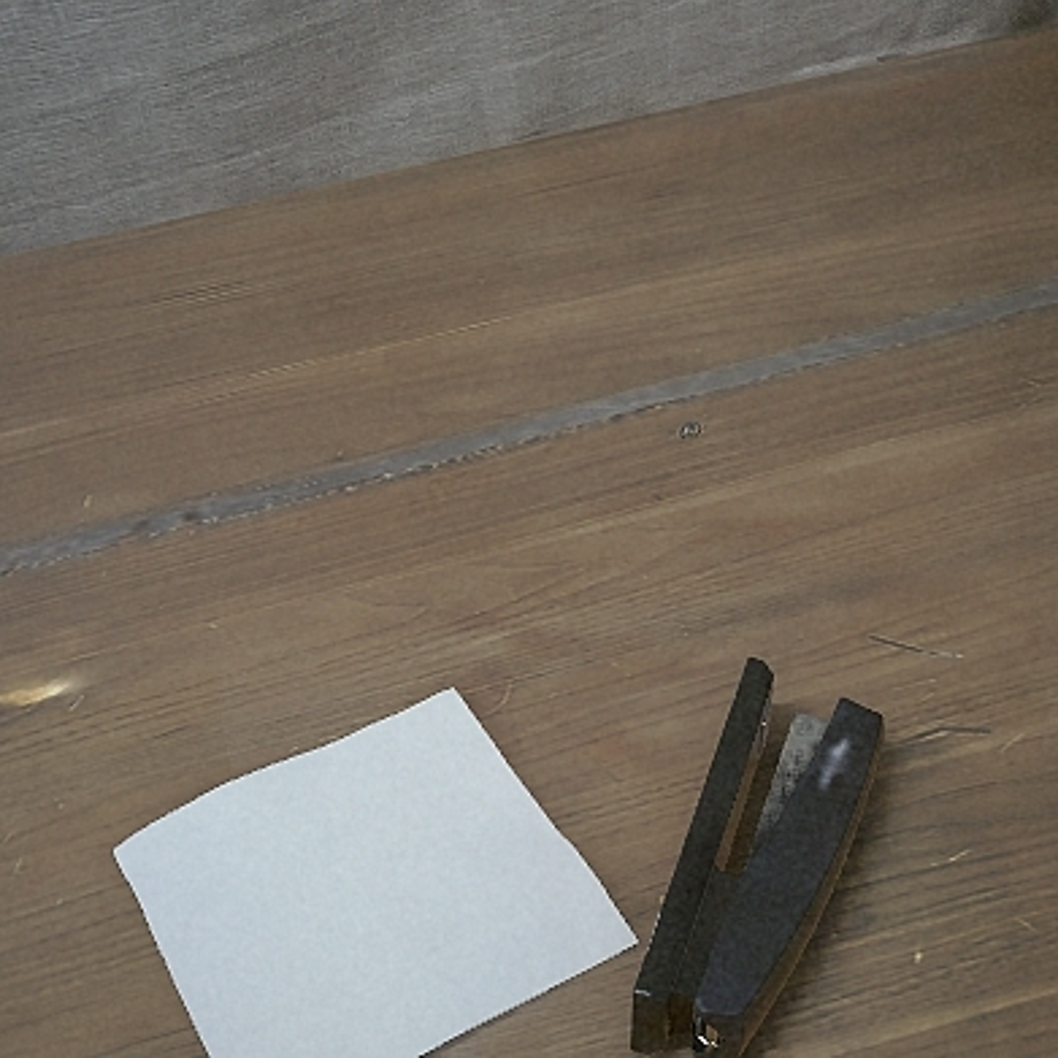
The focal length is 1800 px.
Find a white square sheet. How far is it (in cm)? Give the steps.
Location: (385, 837)
Endpoints: (180, 992), (540, 807)
Span in pixels = sqrt((540 - 180)**2 + (992 - 807)**2) = 405 px
Physical span ~ 14.8 cm
Depth = focal length * physical span / span in pixels = 1800 * 14.8 / 405 = 65.8 cm
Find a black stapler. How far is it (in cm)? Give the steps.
Location: (805, 821)
Endpoints: (682, 850), (827, 900)
Span in pixels = sqrt((827 - 682)**2 + (900 - 850)**2) = 153 px
Physical span ~ 5.4 cm
Depth = focal length * physical span / span in pixels = 1800 * 5.4 / 153 = 63.5 cm
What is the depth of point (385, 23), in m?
1.008
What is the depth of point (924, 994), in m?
0.615
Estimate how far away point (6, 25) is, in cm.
94.8
